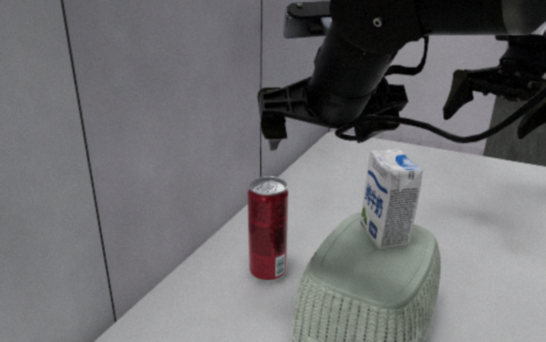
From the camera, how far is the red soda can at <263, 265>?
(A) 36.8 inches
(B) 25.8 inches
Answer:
B
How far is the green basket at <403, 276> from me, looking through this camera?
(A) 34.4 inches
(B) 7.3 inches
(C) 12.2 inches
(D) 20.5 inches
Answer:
D
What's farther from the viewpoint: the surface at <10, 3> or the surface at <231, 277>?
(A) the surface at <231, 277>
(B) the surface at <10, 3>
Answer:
A
